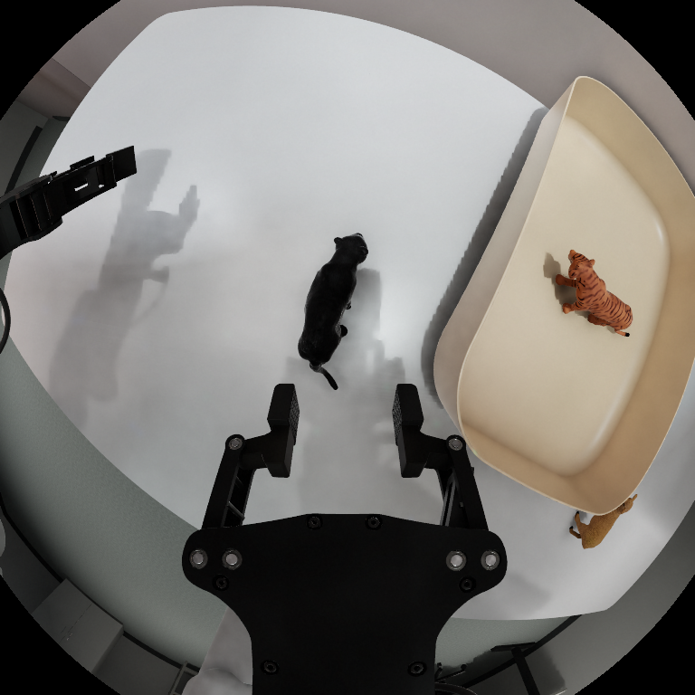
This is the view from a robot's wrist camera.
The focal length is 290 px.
- At what distance from the camera does the tan animal toy at pixel [594, 539] appear? Tell me briefly.
- Looks like 184 mm.
- The black panther toy at pixel [337, 276] is how far from the camera? Tell me briefly.
- 163 mm from the camera.
- Is the point at [260, 597] or the point at [163, 544] the nearer one? Answer in a sentence.
- The point at [260, 597] is closer.
- In this picture, how far from the camera is the point at [557, 174]? Tell me briefly.
- Around 186 mm.
